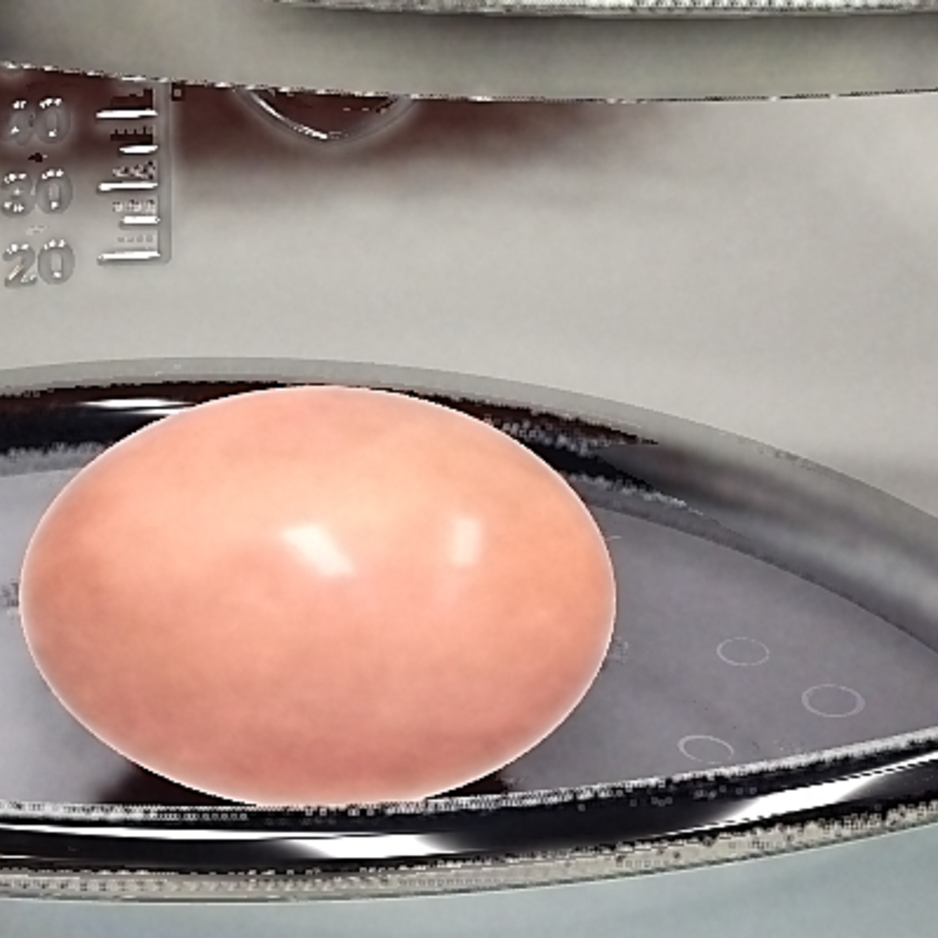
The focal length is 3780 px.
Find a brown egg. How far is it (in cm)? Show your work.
Position in the image: (182, 586)
Edge pixels: (18, 595), (615, 595)
Span in pixels = 615 − 18 = 597 px
True span ≈ 5.8 cm
Distance from the camera = focal length × true span ÷ span in pixels = 3780 × 5.8 ÷ 597 = 36.7 cm
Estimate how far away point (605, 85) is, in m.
0.20
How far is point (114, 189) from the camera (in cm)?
42.9
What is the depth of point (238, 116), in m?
0.43
